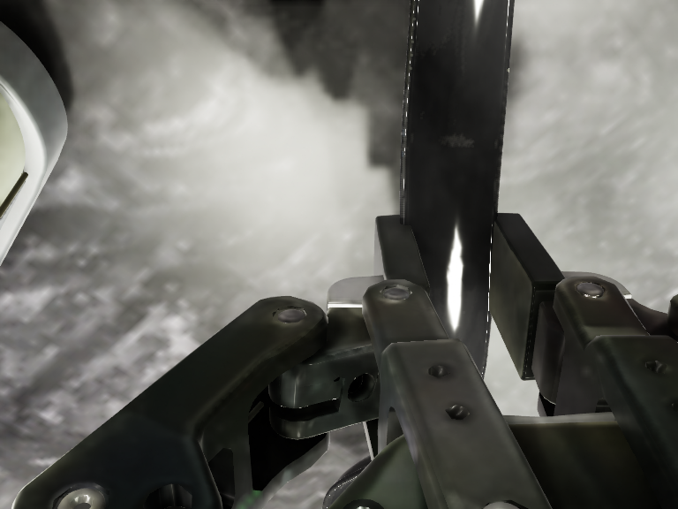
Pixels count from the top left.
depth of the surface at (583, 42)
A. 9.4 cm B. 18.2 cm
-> B.
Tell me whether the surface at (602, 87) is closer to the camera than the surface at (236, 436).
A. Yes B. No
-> B.
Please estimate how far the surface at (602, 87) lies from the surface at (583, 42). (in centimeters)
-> 1.4 cm
